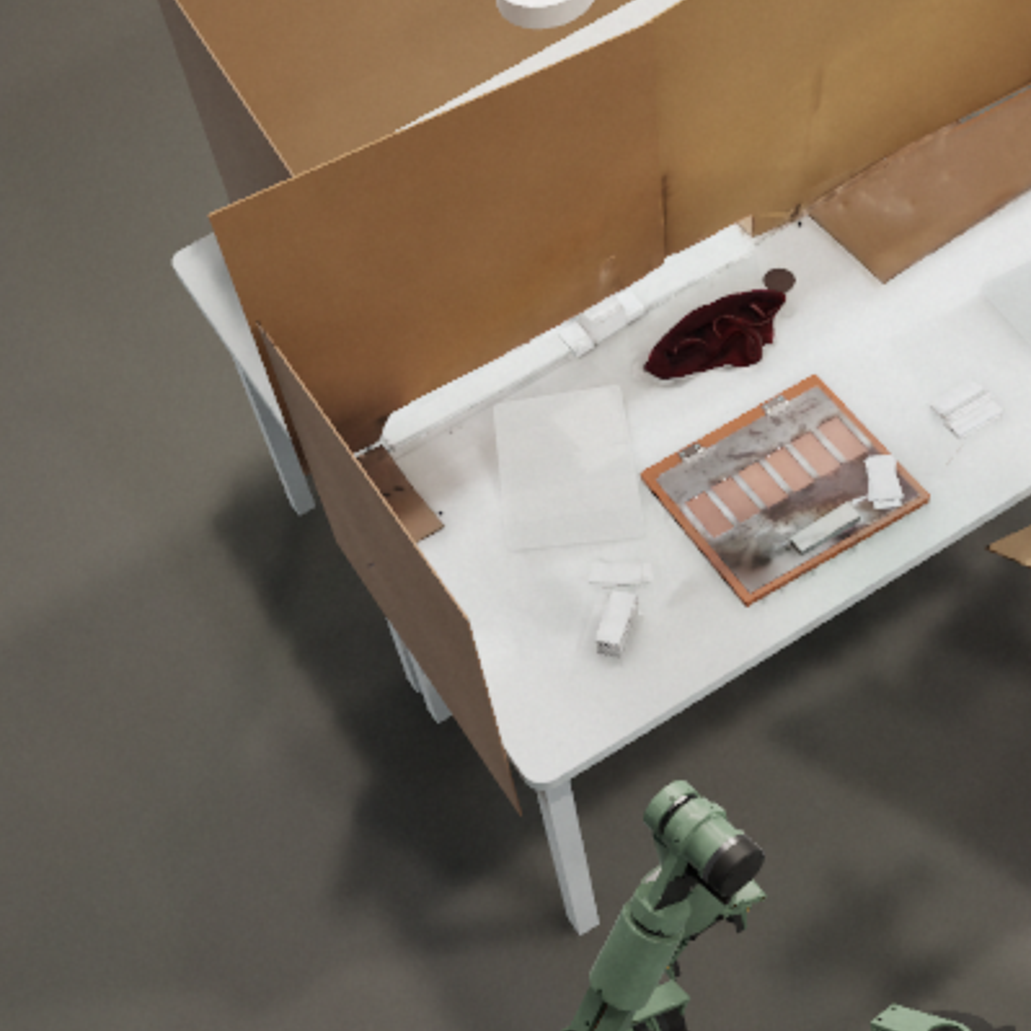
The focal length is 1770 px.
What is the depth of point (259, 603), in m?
3.567
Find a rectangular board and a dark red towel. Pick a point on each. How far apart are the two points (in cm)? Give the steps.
Rectangular board: at (773, 549), depth ≈ 251.5 cm
Dark red towel: at (680, 352), depth ≈ 271.0 cm
Offset in the image plane ≈ 32.4 cm
Depth offset = 271.0 - 251.5 = 19.5 cm
Total distance = √(offset in the image plane² + depth offset²) = √(32.4² + 19.5²) = 37.8 cm
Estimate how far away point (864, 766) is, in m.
3.127
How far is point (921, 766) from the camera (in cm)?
310.5
